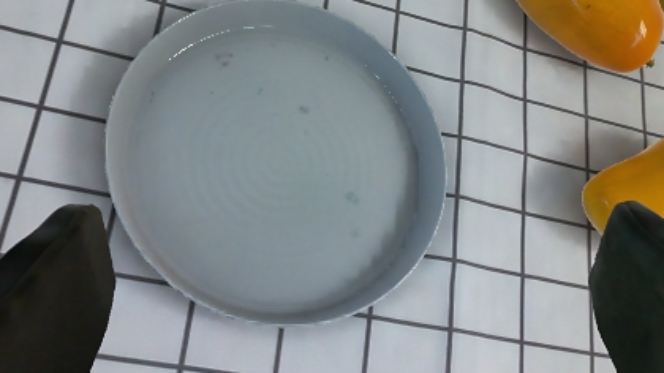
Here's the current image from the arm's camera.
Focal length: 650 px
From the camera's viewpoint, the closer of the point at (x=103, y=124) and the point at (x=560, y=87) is the point at (x=103, y=124).
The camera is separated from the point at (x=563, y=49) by 0.453 m.
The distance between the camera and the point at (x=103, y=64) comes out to 0.350 m.
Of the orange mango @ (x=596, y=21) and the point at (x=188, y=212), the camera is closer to the point at (x=188, y=212).
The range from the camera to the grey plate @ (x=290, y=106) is 0.373 m.
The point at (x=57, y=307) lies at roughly 0.104 m from the camera.
